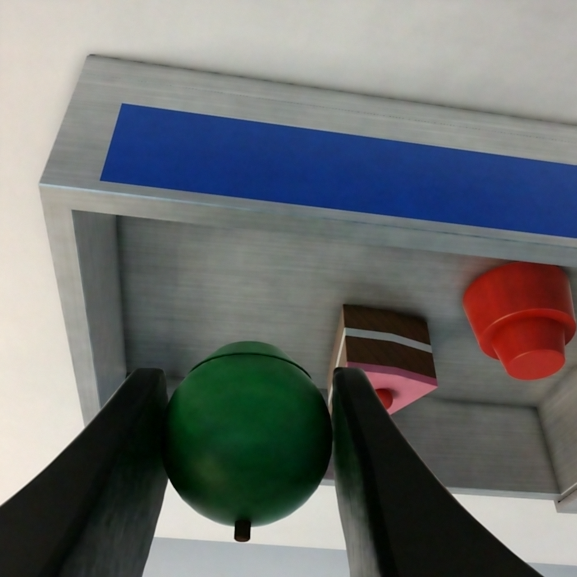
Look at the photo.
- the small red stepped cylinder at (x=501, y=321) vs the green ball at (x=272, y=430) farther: small red stepped cylinder
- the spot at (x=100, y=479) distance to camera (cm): 9.3
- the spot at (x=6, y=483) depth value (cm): 35.1
